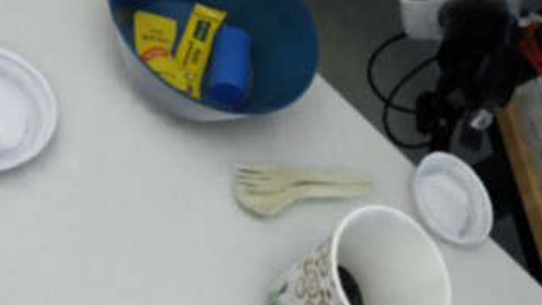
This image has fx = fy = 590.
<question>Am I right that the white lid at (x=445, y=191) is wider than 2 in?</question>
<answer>yep</answer>
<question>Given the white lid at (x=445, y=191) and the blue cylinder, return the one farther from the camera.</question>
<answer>white lid</answer>
